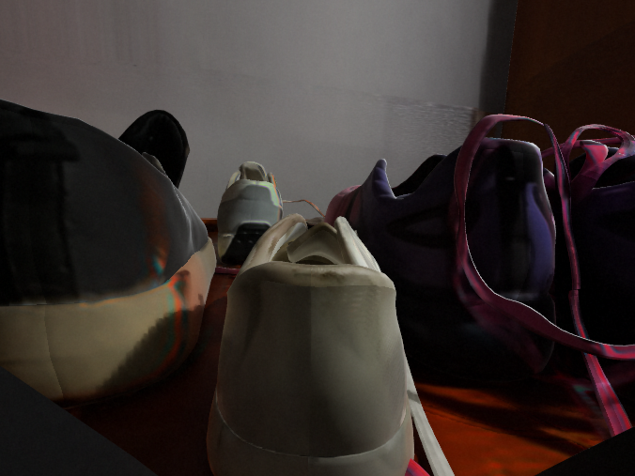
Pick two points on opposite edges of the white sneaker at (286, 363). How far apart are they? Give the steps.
Physical size ~ 5.2 cm
Edge pixels: (219, 360), (406, 371)
Size in pixels = sqrt((406 - 219)**2 + (371 - 360)**2) = 187 px
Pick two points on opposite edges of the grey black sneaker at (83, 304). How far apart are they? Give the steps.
Physical size ~ 10.6 cm
Edge pixels: (76, 407), (96, 127)
Size in pixels = sqrt((96 - 76)**2 + (407 - 127)**2) = 281 px
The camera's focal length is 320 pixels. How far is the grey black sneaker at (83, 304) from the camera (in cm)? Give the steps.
Distance from the camera = focal length * physical size / size in pixels = 320 * 10.6 / 281 = 12.1 cm
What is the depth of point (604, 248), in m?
0.141
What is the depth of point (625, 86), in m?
0.402
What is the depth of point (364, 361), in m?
0.075
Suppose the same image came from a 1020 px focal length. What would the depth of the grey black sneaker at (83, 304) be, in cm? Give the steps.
Distance from the camera = focal length * physical size / size in pixels = 1020 * 10.6 / 281 = 38.5 cm
